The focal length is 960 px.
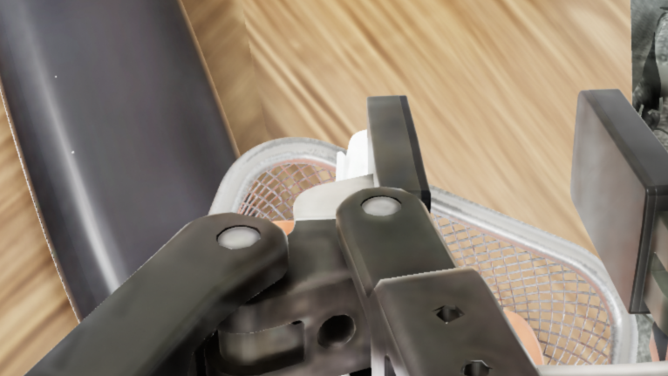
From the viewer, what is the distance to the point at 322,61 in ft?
1.197

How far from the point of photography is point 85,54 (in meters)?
0.299

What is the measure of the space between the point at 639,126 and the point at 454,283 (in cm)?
6.3

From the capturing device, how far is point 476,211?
0.716 ft

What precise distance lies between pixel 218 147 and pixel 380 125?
15.0 centimetres

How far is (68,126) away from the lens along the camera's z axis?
28.9 centimetres

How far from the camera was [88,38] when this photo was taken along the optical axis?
11.88 inches

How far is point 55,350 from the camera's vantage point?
10.0 centimetres

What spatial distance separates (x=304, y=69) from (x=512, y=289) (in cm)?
15.2

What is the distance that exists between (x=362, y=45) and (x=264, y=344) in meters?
0.263

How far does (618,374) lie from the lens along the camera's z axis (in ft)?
0.327

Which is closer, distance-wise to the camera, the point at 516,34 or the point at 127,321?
the point at 127,321

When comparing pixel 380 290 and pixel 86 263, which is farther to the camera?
pixel 86 263

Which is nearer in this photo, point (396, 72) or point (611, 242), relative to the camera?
point (611, 242)

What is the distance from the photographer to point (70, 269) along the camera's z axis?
27.9cm

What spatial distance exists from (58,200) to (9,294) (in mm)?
35

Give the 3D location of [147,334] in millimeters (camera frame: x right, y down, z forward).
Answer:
(-20, 15, 102)

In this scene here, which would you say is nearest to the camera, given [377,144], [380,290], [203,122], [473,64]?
[380,290]

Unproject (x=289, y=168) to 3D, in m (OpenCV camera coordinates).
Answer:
(-0.015, -0.007, 0.339)

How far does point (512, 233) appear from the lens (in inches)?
8.61

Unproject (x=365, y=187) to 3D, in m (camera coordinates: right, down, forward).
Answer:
(0.005, 0.000, 0.141)

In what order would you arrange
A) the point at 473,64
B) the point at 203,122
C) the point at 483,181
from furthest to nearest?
the point at 473,64
the point at 483,181
the point at 203,122
